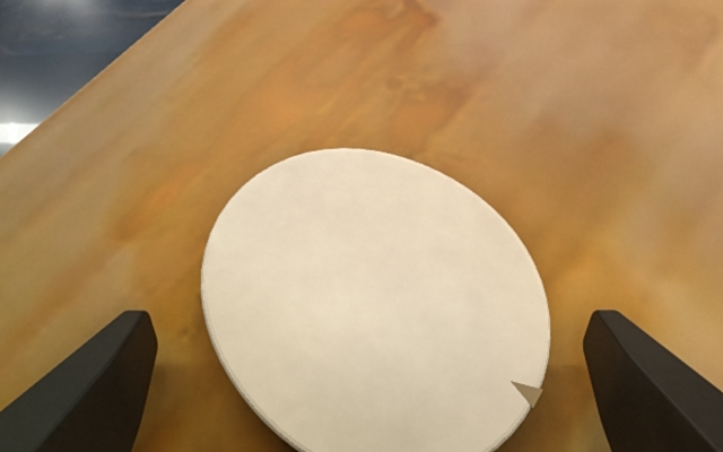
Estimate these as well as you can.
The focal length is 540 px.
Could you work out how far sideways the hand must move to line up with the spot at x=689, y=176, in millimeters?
76 mm right
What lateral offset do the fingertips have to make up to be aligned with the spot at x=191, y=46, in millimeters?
46 mm left
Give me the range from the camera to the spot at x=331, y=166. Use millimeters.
about 106 mm
